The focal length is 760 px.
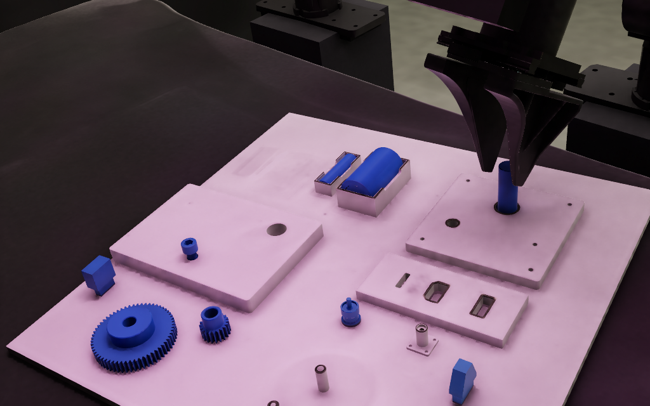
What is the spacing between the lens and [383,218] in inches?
25.78

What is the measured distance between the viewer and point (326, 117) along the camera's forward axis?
82.6 centimetres

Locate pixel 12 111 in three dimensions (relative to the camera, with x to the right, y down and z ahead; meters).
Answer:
(-0.383, -0.111, 0.929)

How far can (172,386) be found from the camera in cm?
52.7

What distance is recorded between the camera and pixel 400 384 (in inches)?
19.87

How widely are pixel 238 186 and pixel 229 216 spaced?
68mm

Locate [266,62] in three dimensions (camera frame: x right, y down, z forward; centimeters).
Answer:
(-7.3, -17.8, 95.9)

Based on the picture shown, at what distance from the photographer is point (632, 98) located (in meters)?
0.77

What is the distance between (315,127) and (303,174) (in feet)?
0.29

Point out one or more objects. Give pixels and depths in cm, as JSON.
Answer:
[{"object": "large blue cylinder", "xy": [384, 166], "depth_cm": 66.9}, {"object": "blue block", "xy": [95, 276], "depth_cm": 60.0}, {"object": "small blue peg", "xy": [190, 248], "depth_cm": 60.8}, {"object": "blue disc gear", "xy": [133, 334], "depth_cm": 54.4}, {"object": "small blue round fitting", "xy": [348, 319], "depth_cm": 55.0}]

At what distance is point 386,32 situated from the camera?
1.09 meters

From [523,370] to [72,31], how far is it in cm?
88.5

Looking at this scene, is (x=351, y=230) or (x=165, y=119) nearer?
(x=351, y=230)

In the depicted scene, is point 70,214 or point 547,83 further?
point 70,214

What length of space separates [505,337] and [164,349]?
242 millimetres

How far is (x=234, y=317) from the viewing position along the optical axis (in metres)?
0.58

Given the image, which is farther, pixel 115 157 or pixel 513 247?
pixel 115 157

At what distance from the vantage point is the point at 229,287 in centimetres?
58.5
